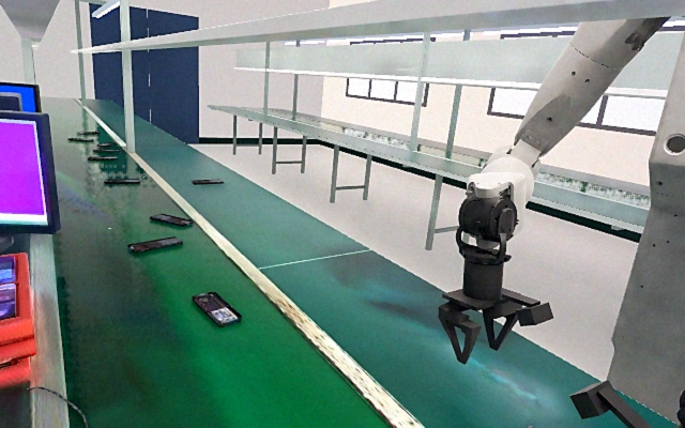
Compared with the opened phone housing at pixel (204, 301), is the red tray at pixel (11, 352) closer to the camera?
Yes

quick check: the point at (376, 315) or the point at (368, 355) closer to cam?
point at (368, 355)

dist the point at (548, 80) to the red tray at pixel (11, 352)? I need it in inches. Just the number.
42.5

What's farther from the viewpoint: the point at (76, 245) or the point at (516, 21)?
point at (76, 245)

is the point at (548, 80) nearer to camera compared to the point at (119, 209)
Yes

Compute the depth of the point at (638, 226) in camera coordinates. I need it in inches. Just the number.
77.1

